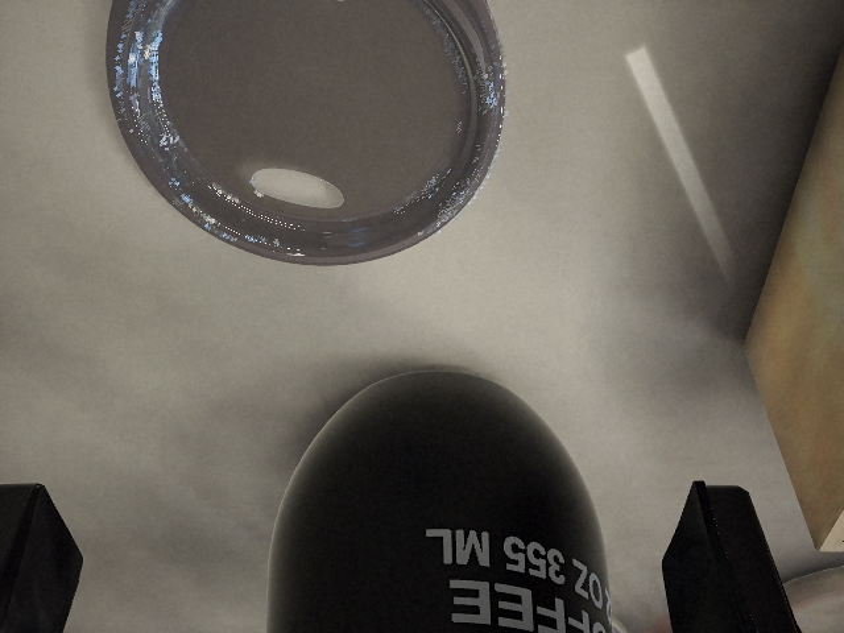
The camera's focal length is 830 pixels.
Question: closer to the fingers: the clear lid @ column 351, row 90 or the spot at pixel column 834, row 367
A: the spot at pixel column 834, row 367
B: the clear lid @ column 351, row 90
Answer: B

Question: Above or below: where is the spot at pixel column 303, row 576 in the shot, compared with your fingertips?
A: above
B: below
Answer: B

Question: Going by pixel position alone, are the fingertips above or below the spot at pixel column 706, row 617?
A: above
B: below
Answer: A

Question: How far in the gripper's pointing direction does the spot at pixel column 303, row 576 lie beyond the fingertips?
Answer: 1.8 centimeters.

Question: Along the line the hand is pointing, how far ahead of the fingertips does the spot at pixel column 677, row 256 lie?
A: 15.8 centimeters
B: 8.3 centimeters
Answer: B

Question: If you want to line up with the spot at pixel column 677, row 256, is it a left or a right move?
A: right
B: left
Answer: A

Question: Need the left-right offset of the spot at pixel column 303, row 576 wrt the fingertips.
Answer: 2.0 centimeters to the left.

